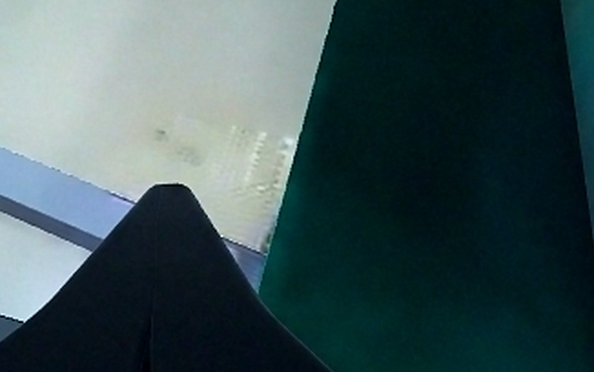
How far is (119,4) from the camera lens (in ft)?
4.22

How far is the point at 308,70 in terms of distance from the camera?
123.6 centimetres

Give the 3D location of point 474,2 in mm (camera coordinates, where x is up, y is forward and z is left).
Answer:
(58, 214, -54)

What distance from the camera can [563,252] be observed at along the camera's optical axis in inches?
6.34

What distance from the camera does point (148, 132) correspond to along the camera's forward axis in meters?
1.09

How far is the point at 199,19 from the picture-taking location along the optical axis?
128.7 cm

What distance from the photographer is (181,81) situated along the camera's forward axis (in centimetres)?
117.7

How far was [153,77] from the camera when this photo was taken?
117.4cm

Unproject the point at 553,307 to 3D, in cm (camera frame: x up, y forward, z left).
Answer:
(-2.6, 15.2, -5.3)

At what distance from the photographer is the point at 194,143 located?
1094mm

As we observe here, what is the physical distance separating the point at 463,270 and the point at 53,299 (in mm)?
124

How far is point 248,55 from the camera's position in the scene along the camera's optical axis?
1.24m

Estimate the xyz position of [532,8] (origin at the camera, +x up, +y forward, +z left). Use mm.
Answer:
(56, 216, -71)
